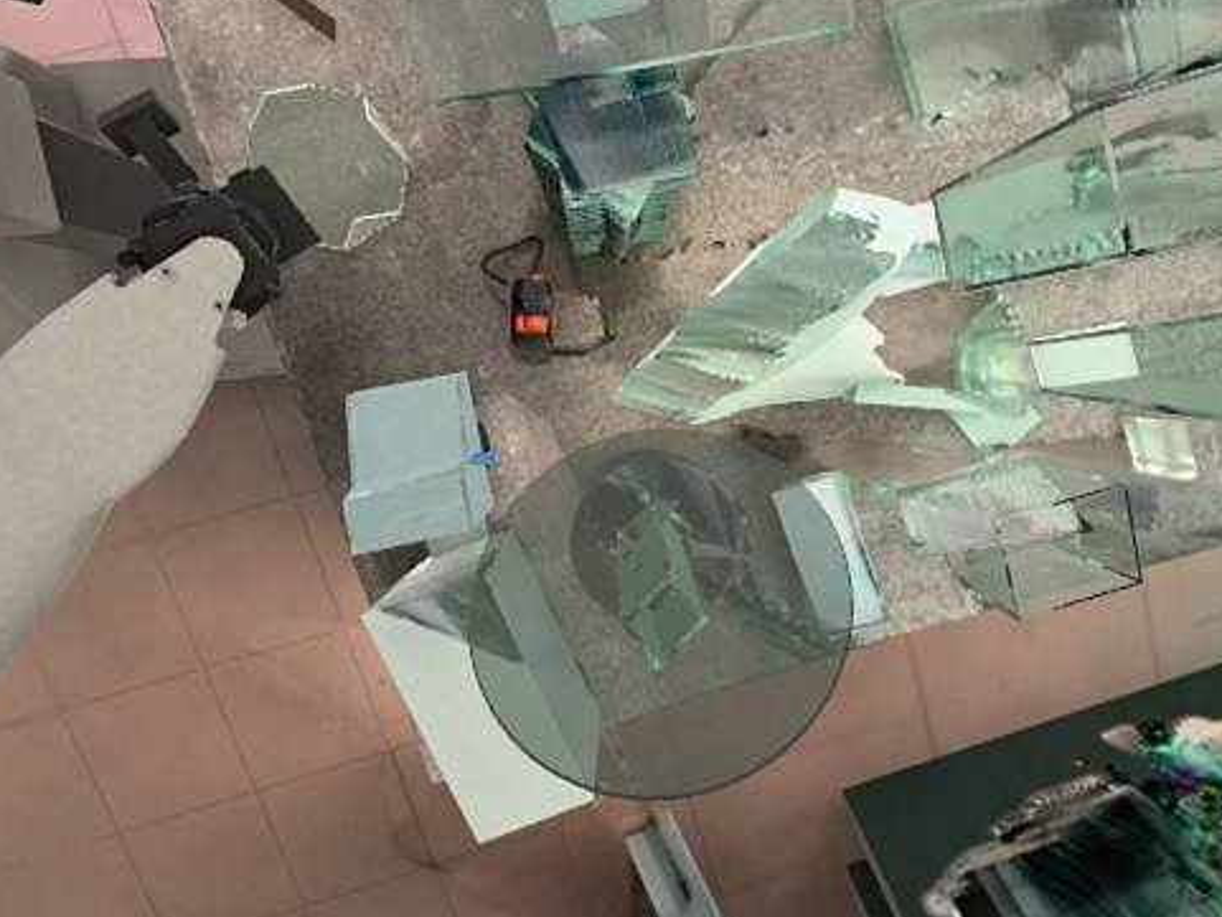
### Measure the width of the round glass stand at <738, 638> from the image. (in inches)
~11.1 inches

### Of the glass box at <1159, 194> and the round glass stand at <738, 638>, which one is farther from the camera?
the glass box

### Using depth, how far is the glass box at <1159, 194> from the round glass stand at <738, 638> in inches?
~24.0 inches

